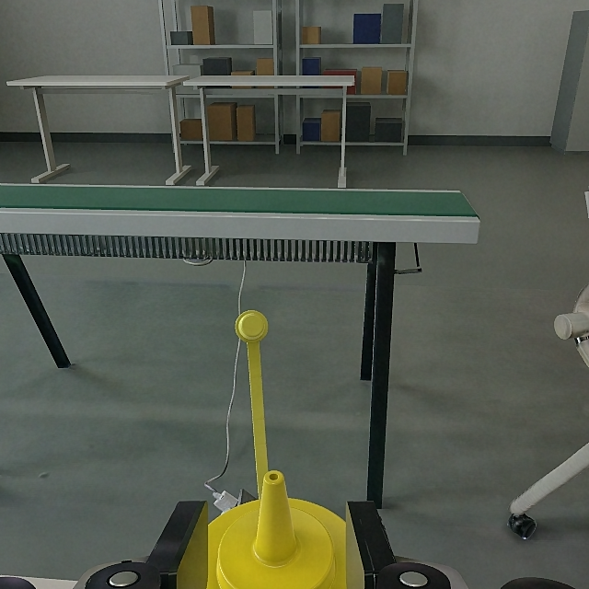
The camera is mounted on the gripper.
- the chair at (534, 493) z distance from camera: 1.21 meters
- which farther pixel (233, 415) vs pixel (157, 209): Pixel (233, 415)
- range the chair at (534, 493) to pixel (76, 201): 1.25 meters
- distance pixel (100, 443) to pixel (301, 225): 0.89 meters
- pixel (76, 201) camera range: 1.38 meters
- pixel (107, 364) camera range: 1.99 meters
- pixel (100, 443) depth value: 1.61 meters
